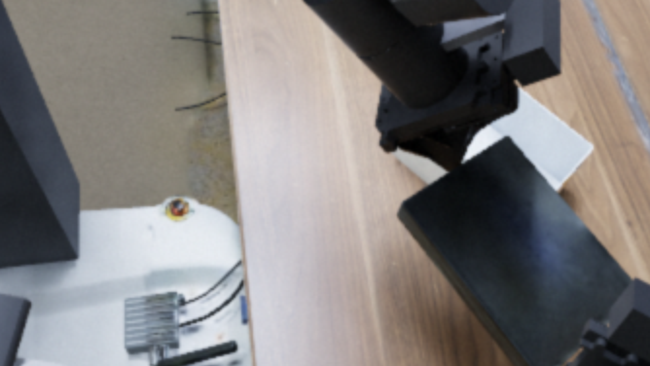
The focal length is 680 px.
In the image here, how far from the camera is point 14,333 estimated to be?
0.592 feet

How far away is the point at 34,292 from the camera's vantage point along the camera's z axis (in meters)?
1.132

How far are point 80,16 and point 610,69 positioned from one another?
4.860ft

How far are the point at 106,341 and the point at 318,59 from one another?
622 mm

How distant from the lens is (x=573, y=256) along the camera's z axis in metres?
0.501

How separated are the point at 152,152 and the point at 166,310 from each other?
2.154ft

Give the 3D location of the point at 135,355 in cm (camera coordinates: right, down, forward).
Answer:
(-28.4, 26.7, 112.2)

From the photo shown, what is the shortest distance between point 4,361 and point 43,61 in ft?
5.803

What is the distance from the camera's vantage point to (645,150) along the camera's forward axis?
742mm

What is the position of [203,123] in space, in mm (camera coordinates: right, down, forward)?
(-286, -146, 1755)

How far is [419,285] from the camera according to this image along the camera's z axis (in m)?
0.638

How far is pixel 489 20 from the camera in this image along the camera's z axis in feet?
1.328

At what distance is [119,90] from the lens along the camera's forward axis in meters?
1.783

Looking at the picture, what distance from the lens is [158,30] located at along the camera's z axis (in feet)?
6.197

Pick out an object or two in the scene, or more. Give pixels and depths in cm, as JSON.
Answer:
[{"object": "black box lid", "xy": [522, 304], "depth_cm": 48.0}]
